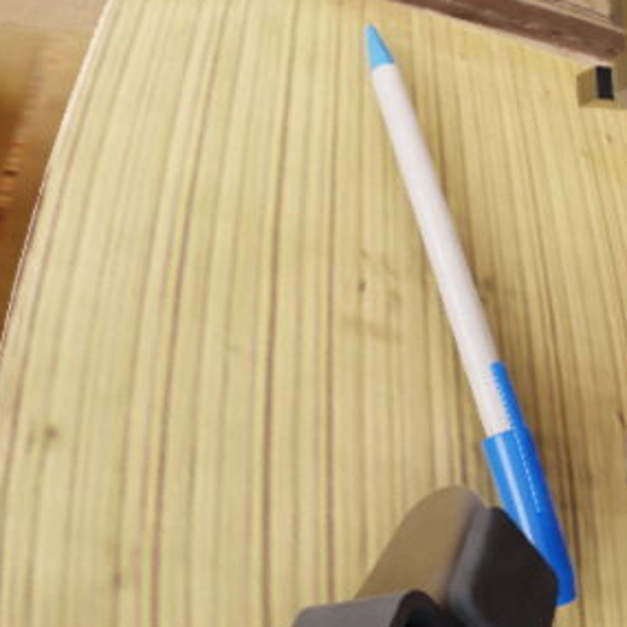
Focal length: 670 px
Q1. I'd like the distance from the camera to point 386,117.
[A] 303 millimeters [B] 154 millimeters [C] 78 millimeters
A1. B

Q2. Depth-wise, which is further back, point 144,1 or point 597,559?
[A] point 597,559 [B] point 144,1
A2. B

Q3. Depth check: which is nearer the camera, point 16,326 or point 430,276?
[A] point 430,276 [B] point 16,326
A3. B

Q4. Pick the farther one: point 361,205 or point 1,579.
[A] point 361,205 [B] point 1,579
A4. A

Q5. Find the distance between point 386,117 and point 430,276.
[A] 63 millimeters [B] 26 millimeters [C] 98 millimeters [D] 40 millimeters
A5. D

